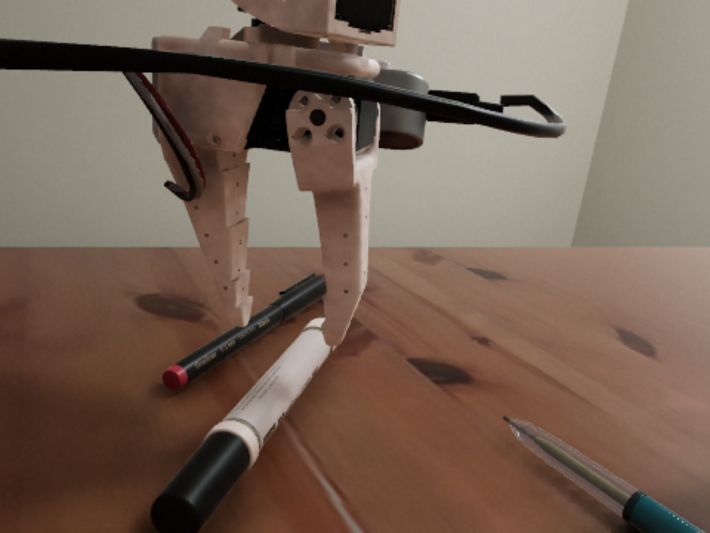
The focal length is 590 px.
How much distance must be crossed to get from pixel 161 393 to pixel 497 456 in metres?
0.128

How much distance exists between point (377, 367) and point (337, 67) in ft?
0.482

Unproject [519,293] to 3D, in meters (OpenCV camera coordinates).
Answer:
(0.117, 0.019, 0.409)

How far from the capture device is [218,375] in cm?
24.6

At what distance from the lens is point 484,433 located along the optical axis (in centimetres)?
22.6

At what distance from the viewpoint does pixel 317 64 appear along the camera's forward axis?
0.166 meters

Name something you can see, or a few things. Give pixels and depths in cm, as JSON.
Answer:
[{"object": "white marker", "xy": [255, 409], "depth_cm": 19.3}, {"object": "black pen", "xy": [216, 347], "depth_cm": 24.8}, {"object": "teal pen", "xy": [645, 514], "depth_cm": 17.4}]

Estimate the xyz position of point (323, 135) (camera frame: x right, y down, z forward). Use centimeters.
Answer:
(-0.9, -3.8, 17.1)

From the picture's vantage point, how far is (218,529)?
0.535 ft

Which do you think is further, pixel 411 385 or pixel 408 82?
pixel 411 385

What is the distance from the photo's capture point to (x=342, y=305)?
204mm

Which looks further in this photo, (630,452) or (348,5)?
(630,452)

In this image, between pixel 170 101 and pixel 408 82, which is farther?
pixel 408 82

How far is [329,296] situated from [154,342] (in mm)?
106

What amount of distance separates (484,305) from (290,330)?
0.139m

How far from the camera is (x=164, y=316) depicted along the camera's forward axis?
0.976 ft

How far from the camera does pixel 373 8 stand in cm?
16.6

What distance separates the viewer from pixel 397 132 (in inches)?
8.81
